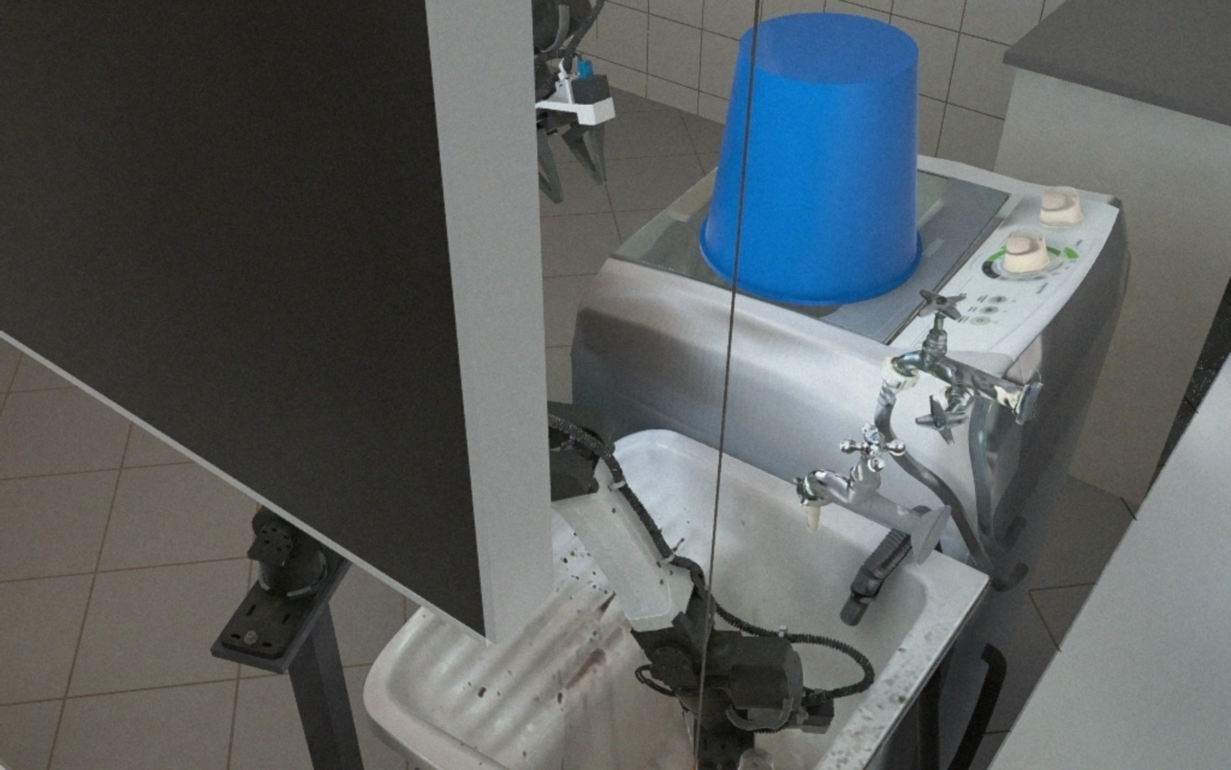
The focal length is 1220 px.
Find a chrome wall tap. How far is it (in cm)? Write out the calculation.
Position in the image: (819, 492)
Opposite edges: (794, 482), (944, 527)
Apparent size = sqrt((944 - 794)^2 + (527 - 482)^2) = 157 px
Actual size ≈ 13.5 cm
Depth = focal length * actual size / apparent size = 1220 * 13.5 / 157 = 104.9 cm
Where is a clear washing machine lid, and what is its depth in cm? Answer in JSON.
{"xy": [947, 199], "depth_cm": 170.6}
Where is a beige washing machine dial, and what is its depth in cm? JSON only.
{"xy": [1022, 247], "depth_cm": 150.5}
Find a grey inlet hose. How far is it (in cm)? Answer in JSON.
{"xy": [981, 404], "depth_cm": 128.9}
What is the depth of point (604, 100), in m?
1.281
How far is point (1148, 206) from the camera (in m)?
2.256
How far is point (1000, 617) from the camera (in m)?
1.925
